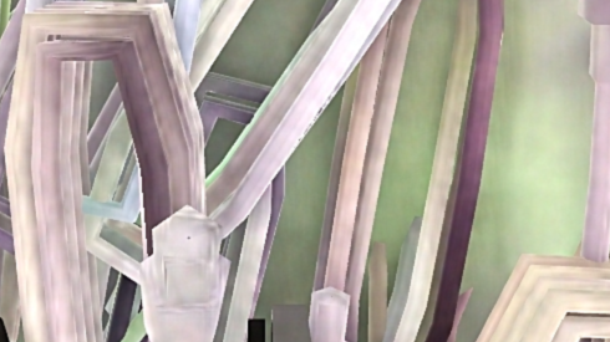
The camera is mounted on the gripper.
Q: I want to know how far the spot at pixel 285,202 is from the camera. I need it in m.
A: ~0.126 m
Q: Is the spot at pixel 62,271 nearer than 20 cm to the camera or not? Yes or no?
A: yes
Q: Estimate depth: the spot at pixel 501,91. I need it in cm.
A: ~12.3 cm
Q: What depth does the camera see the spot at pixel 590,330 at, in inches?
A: ~3.5 in
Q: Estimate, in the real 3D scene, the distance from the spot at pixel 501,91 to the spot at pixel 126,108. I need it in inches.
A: ~2.4 in
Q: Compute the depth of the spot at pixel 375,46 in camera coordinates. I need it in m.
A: ~0.112 m
